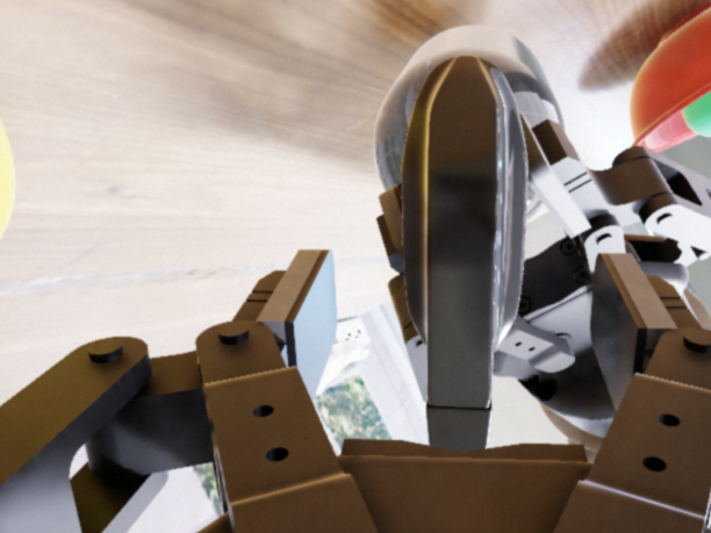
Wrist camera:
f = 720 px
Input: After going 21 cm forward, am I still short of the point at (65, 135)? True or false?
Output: false
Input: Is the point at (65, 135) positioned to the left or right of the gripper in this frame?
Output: left
